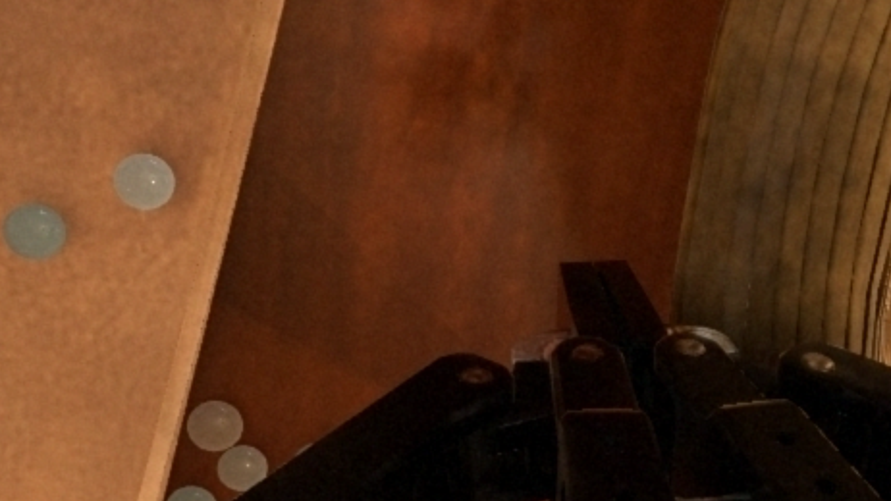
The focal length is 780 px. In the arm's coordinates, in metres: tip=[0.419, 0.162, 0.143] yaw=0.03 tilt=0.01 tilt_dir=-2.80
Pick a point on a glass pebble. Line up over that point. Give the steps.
Glass pebble: at (31, 222)
Where the gripper would land: (538, 172)
Offset right in the picture ~ -0.161 m
Offset up in the picture ~ -0.011 m
Picture right, in the arm's axes = (cos(yaw), sin(yaw)) = (cos(0.03), sin(0.03)) = (1.000, 0.030)
Picture up, in the arm's axes = (-sin(yaw), cos(yaw)) = (-0.030, 1.000)
Move = offset right * picture right + offset up * picture up = -0.161 * (1.000, 0.030) + (-0.011) * (-0.030, 1.000) = (-0.161, -0.016) m
Target = tip + move = (0.419, 0.162) + (-0.161, -0.016) = (0.258, 0.146) m
Length of the move = sqrt((-0.161)**2 + (-0.016)**2) = 0.162 m
Lined up already (within 0.02 m)? 0.162 >= 0.02, so no
